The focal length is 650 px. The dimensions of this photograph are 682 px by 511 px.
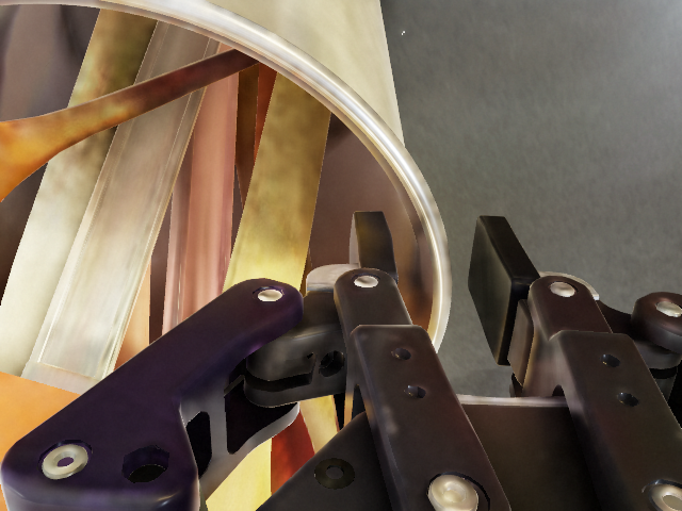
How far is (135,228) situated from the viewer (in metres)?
0.178

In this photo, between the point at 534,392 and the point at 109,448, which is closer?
the point at 109,448

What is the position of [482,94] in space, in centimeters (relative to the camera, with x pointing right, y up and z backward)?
(6.1, 7.0, -28.3)

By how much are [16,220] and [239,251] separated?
9.6 cm

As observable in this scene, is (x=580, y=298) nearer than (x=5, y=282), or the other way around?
(x=580, y=298)

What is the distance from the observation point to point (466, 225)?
330 millimetres

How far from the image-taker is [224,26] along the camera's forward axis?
0.103 meters

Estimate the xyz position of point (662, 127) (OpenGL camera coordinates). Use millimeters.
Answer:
(143, 57, -292)

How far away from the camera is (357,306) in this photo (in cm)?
11.6

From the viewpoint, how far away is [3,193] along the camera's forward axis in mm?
136

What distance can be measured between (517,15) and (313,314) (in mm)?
190

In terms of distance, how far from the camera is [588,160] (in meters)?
0.304

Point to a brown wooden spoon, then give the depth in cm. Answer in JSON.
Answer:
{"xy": [30, 136], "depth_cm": 13.9}

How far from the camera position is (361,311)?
11.4cm

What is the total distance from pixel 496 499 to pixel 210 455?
0.169 feet

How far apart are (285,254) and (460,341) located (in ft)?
0.762

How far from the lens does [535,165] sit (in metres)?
0.306

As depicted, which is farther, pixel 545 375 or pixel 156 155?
pixel 156 155
